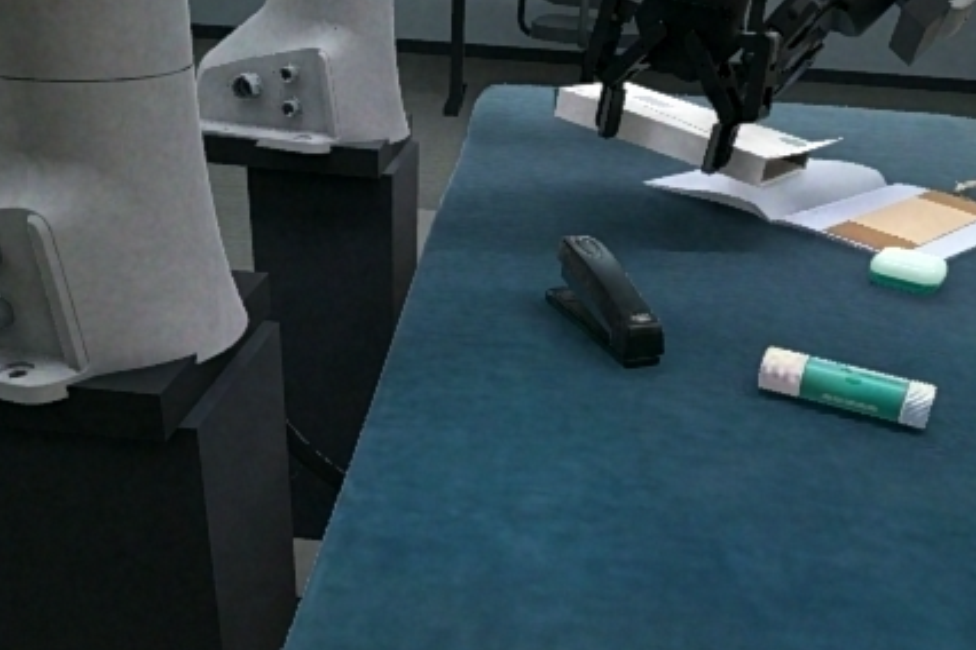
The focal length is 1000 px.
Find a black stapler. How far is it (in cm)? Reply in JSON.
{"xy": [612, 296], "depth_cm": 59.7}
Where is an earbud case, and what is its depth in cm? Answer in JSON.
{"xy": [926, 273], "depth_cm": 72.6}
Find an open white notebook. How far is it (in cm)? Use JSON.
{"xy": [821, 209], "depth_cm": 89.7}
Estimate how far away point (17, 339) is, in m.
0.49
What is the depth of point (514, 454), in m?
0.50
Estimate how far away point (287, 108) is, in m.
0.91
